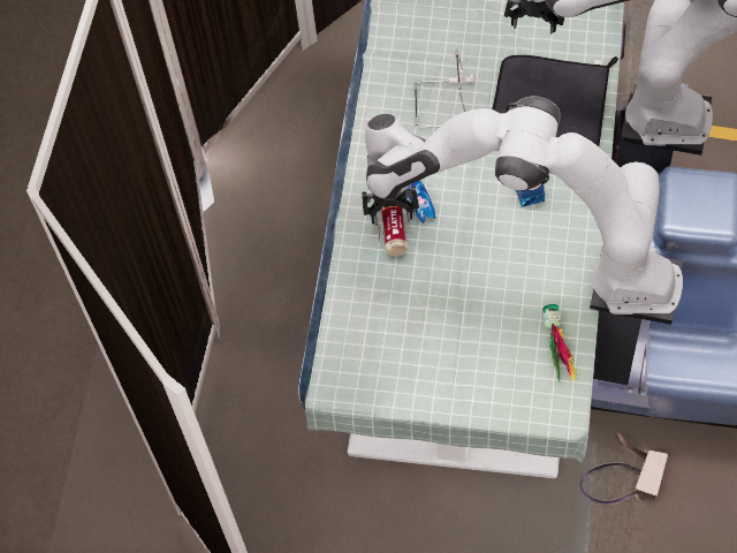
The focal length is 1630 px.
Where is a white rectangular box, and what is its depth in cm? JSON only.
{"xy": [654, 468], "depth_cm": 456.6}
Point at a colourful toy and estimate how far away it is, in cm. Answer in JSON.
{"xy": [553, 311], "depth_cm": 399.5}
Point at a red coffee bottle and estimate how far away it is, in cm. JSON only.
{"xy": [394, 237], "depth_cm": 409.4}
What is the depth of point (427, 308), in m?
4.061
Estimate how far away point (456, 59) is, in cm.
422.7
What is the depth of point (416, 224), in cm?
417.5
